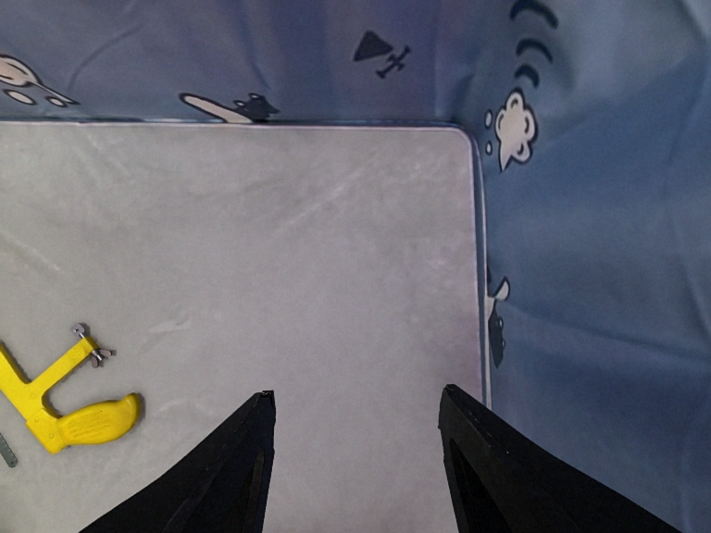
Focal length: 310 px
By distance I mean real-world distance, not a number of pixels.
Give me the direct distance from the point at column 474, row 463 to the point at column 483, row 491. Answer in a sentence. The straight-line distance between the point at column 474, row 463 and the point at column 483, row 491 is 0.016 m.
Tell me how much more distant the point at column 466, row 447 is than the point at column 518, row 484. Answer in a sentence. Relative to the point at column 518, row 484, the point at column 466, row 447 is further back by 0.021 m.
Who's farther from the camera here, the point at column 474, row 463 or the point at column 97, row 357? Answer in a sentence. As for the point at column 474, row 463 and the point at column 97, row 357, the farther away is the point at column 97, row 357.
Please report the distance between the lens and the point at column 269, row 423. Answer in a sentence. The distance between the lens and the point at column 269, row 423 is 0.086 m.
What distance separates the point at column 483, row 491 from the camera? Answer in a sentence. Measured from the camera, the point at column 483, row 491 is 0.074 m away.
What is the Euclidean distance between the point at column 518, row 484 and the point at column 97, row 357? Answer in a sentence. Going straight from the point at column 518, row 484 to the point at column 97, row 357 covers 0.459 m.
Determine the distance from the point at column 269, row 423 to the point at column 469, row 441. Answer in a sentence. The point at column 269, row 423 and the point at column 469, row 441 are 0.051 m apart.
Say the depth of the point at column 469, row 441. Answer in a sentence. Seen from the camera, the point at column 469, row 441 lies at a depth of 0.068 m.
